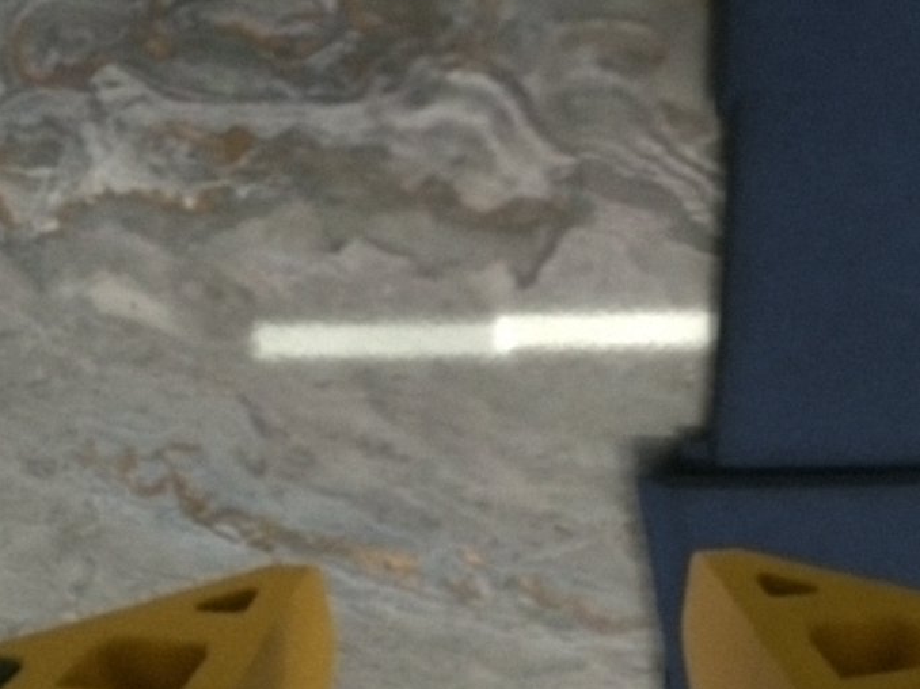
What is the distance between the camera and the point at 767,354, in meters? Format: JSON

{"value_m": 0.146}

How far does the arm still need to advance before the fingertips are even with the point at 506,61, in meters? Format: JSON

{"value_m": 0.060}

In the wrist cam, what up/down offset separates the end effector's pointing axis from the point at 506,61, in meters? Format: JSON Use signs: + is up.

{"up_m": 0.046}

